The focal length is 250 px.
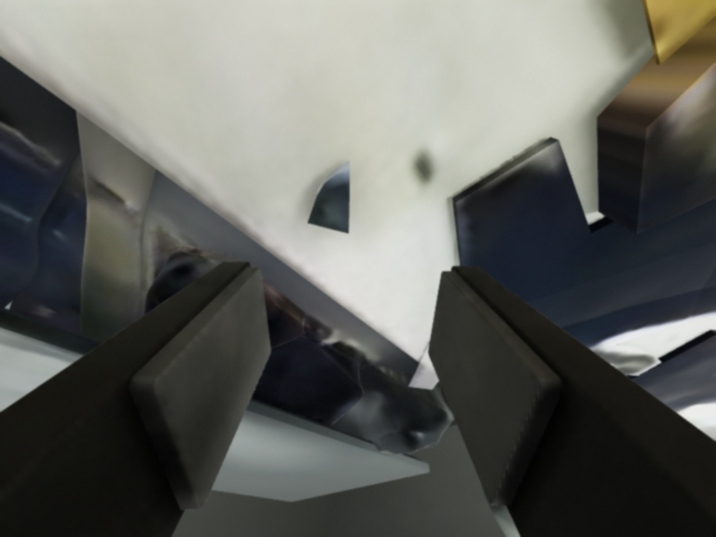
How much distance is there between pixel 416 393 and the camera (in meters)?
0.984

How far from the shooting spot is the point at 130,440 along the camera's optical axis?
0.029 m

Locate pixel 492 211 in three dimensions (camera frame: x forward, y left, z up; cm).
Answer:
(10.6, -5.8, 2.5)

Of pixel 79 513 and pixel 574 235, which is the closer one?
pixel 79 513

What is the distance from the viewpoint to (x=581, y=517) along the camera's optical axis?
0.091 feet

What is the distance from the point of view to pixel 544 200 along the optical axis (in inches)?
4.05

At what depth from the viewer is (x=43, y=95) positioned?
34.8cm

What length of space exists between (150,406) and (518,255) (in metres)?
0.140

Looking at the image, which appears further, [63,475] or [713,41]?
[713,41]

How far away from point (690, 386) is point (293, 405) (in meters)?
0.755

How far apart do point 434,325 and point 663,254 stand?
0.144 metres

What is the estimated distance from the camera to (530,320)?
4.1cm

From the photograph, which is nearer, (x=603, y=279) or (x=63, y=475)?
(x=63, y=475)

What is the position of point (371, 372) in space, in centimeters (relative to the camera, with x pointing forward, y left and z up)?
(99.6, -5.4, -41.7)

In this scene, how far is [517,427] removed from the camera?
34mm

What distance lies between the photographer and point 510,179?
0.099 meters

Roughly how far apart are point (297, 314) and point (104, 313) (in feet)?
1.592
